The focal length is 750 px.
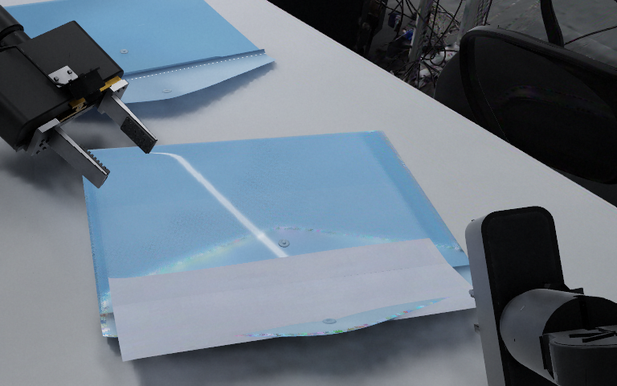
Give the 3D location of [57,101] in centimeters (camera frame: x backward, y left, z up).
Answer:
(-70.9, 23.8, 8.6)

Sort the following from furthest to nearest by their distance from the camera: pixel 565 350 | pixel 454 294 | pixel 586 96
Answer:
pixel 586 96, pixel 454 294, pixel 565 350

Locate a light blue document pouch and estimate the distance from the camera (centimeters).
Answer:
(353, 176), 79.3 centimeters

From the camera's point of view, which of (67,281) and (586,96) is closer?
(67,281)

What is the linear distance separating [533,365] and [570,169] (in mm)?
1214

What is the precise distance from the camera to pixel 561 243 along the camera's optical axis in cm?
75.2

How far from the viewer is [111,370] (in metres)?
0.56

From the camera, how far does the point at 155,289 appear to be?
62.4 centimetres

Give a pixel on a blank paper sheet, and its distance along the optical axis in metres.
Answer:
(140,313), 0.595 metres

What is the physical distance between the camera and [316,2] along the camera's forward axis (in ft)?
8.11

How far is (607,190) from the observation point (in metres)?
2.21

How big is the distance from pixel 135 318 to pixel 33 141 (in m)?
0.22

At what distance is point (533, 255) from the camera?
1.534ft

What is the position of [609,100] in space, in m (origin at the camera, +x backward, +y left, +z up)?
(-1.402, -0.564, 0.174)

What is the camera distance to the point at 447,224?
752 mm

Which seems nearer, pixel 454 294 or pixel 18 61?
pixel 454 294

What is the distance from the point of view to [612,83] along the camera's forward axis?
4.511 ft

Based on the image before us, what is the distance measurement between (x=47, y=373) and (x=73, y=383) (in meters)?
0.02

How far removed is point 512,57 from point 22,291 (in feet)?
4.72
